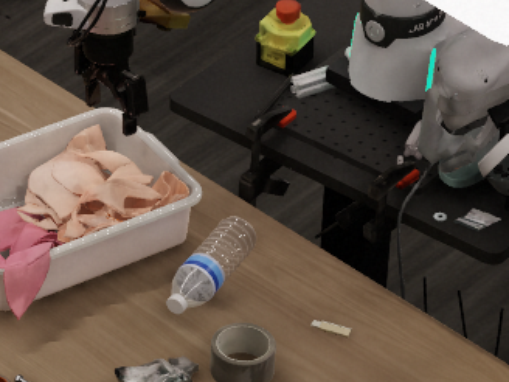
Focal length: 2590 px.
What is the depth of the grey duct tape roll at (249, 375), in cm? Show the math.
Actual size ≈ 8.7 cm
Opposite edges: (211, 357), (274, 357)
Size in pixels = 274 − 211 = 63 px
Depth = focal length × actual size ÷ size in pixels = 2590 × 8.7 ÷ 63 = 357.7 cm
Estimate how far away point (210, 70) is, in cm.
405.1
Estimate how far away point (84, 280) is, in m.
3.724
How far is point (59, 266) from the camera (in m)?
3.674
